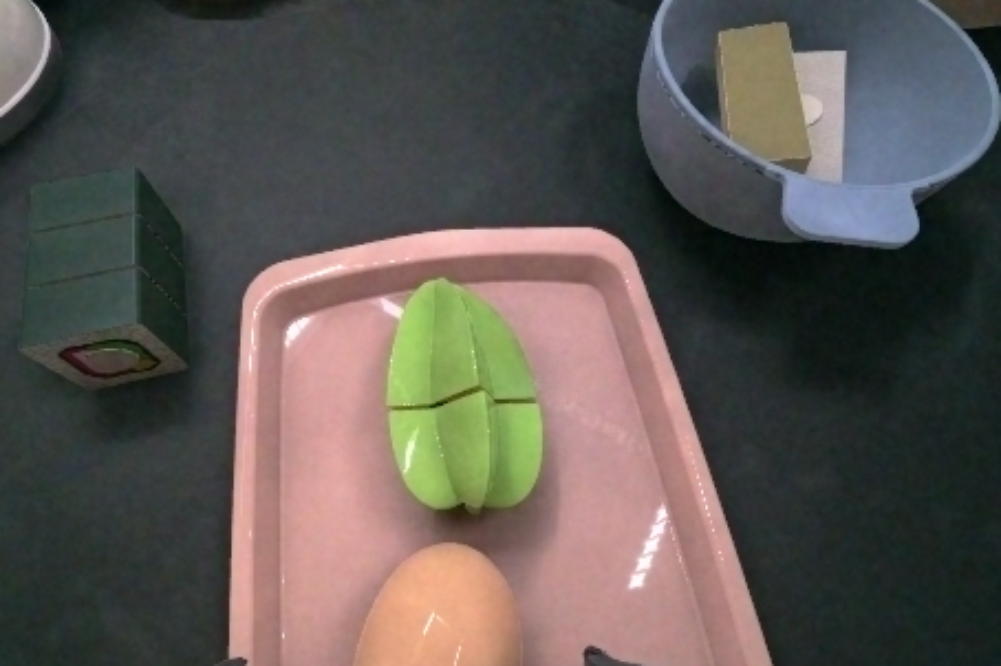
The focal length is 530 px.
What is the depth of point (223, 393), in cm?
19.3
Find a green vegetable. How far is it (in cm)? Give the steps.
Position in the image: (446, 369)
Edge pixels: (388, 407), (533, 383)
Size in pixels = sqrt((533 - 388)**2 + (407 - 383)**2) = 147 px
Real size ~ 4.6 cm
Distance from the camera = focal length * real size / size in pixels = 530 * 4.6 / 147 = 16.6 cm
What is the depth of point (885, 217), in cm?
15.8
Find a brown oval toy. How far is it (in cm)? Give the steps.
Position in the image: (424, 645)
Edge pixels: (357, 646), (521, 646)
Size in pixels = 521 - 357 = 164 px
Real size ~ 4.0 cm
Distance from the camera = focal length * real size / size in pixels = 530 * 4.0 / 164 = 12.9 cm
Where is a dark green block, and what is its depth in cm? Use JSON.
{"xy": [115, 323], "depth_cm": 16.3}
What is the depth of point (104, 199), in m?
0.182
